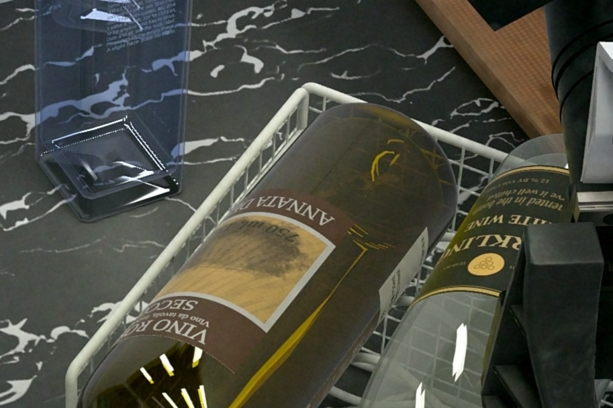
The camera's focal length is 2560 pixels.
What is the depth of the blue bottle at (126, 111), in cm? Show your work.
Real size ≈ 7.7 cm
Edge pixels: (35, 111), (186, 111)
Apparent size = 186 - 35 = 151 px
Depth = focal length · real size / apparent size = 2560 · 7.7 / 151 = 130.5 cm
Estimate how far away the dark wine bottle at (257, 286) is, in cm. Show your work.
Real size ≈ 7.3 cm
Edge pixels: (205, 240), (348, 366)
Apparent size = √((348 - 205)² + (366 - 240)²) = 191 px
Depth = focal length · real size / apparent size = 2560 · 7.3 / 191 = 97.8 cm
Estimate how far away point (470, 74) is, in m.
1.340
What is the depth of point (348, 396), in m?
1.147
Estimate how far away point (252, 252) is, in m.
0.958
